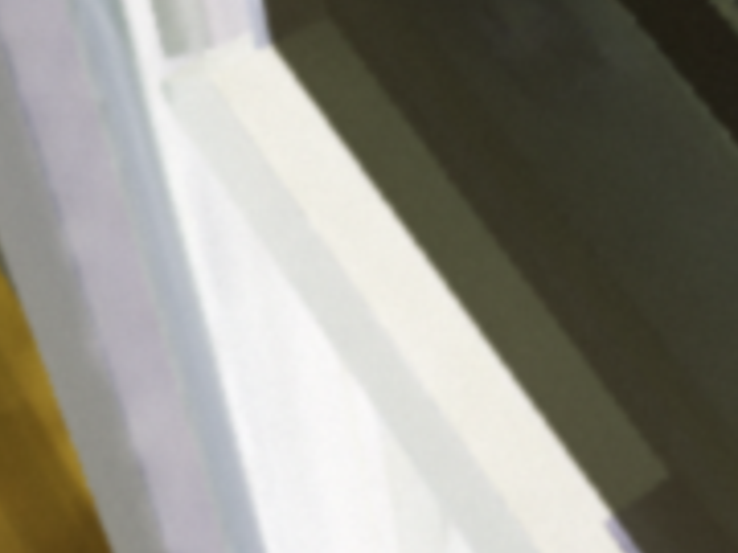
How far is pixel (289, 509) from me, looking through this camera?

The camera is separated from pixel (289, 509) by 716 millimeters.

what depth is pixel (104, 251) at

Pixel (104, 251) has a depth from the camera of 632 millimeters.

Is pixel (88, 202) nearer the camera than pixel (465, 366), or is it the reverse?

Between pixel (88, 202) and pixel (465, 366), the one closer to the camera is pixel (465, 366).

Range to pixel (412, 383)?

Pixel (412, 383) has a depth from the camera of 458 millimeters.

